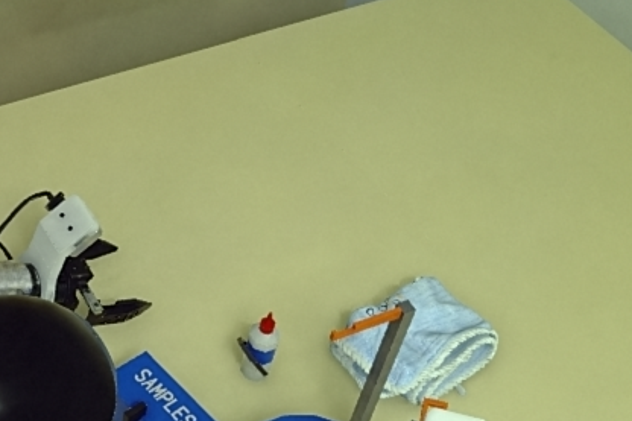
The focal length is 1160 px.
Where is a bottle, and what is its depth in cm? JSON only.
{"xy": [263, 348], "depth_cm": 122.5}
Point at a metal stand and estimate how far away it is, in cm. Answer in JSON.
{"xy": [360, 415], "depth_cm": 117.2}
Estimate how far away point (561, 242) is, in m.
1.522
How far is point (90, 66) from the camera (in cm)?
212.5
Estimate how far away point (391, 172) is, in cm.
154.7
